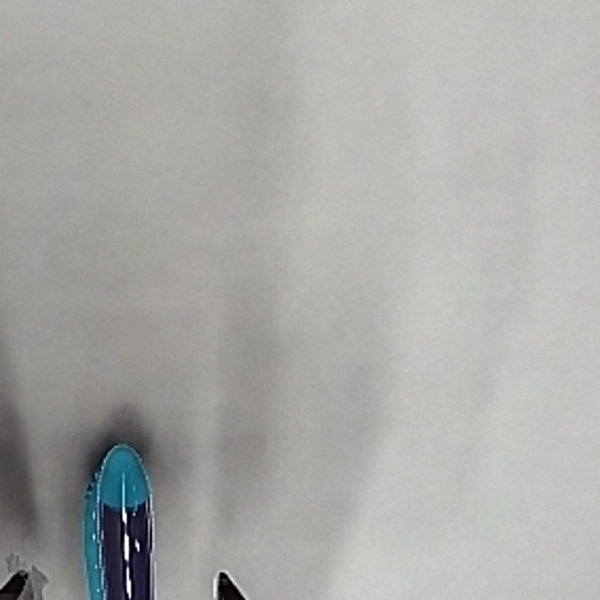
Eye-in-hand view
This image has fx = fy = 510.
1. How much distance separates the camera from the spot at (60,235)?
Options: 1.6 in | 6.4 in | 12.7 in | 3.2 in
3.2 in
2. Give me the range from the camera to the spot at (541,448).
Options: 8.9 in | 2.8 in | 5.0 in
5.0 in
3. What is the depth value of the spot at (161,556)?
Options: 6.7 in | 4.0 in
4.0 in
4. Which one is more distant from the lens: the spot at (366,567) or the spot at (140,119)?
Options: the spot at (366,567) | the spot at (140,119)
the spot at (366,567)
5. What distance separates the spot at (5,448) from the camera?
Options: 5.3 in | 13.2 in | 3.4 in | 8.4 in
3.4 in
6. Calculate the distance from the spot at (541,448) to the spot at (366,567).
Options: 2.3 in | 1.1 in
2.3 in
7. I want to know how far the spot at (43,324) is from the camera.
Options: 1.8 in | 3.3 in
3.3 in
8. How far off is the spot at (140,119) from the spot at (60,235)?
1.0 in
